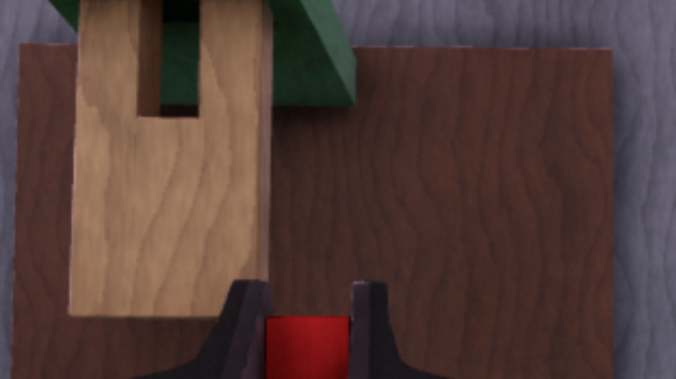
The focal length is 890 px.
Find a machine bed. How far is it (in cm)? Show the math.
Position in the image: (211, 189)
Edge pixels: (74, 155), (270, 158)
Span in pixels = √((270 − 74)² + (158 − 155)²) = 196 px
Real span ≈ 3.5 cm
Depth = focal length × real span ÷ span in pixels = 890 × 3.5 ÷ 196 = 15.9 cm
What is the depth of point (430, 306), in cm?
26.0
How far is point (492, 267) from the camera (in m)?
0.261
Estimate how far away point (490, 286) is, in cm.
26.0
